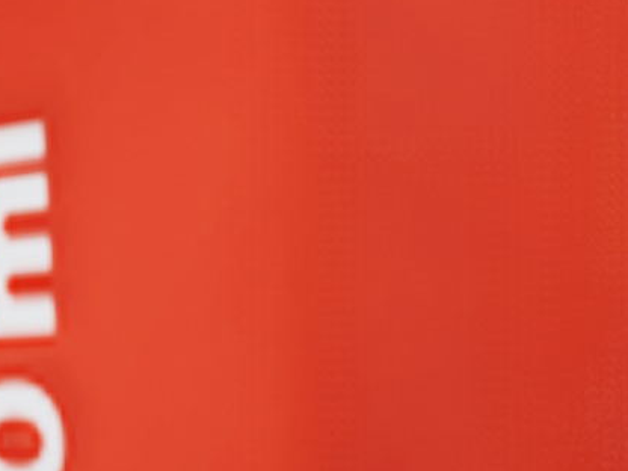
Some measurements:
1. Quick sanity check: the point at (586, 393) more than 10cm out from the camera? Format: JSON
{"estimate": false}
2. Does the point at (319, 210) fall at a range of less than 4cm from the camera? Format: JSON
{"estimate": false}
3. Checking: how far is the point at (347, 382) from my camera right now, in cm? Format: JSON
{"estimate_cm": 7.0}
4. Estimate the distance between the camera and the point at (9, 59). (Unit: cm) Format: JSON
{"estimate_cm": 8.4}
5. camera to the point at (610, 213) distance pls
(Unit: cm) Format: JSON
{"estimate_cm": 6.3}
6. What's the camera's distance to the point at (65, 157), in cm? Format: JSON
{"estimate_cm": 8.1}
